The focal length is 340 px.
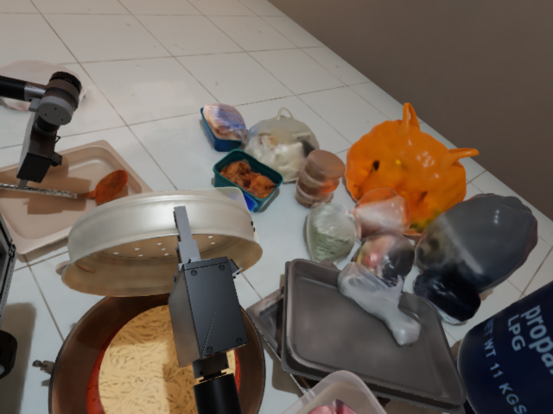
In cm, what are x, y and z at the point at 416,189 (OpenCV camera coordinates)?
(42.2, -5.3, 103.4)

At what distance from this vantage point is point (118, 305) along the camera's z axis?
692 millimetres

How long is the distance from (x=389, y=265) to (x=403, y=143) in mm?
393

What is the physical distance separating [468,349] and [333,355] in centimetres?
32.4

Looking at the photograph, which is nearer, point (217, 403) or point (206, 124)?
point (217, 403)

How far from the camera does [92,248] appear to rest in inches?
16.05

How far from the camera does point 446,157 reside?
1004mm

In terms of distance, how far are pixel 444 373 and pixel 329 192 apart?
1.837 feet

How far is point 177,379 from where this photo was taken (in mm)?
643

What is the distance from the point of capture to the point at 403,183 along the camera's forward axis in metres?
1.048

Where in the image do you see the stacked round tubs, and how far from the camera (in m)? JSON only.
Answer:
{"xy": [320, 184], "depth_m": 1.043}

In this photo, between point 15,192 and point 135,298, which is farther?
point 15,192

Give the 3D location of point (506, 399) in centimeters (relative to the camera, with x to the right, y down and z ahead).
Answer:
(45.0, 37.7, 67.3)

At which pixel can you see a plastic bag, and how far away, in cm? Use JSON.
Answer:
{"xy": [356, 285], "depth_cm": 82.8}

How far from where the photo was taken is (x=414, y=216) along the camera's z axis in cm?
108.5

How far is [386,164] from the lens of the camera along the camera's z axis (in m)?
1.063

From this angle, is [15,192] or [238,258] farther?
[15,192]

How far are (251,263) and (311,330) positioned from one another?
262 mm

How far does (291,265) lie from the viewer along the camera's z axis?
2.714 feet
